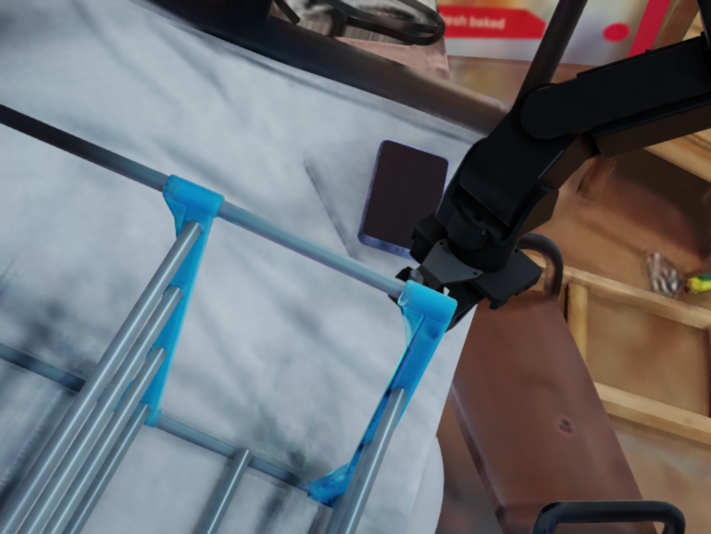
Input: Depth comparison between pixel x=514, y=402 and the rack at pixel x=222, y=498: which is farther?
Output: Pixel x=514, y=402
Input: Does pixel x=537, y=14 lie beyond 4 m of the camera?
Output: No
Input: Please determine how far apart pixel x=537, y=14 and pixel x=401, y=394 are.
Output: 1.49 m
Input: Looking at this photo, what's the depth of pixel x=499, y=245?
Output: 1.17 m
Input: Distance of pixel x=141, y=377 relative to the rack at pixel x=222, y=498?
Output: 0.12 m
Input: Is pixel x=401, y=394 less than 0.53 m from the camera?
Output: No
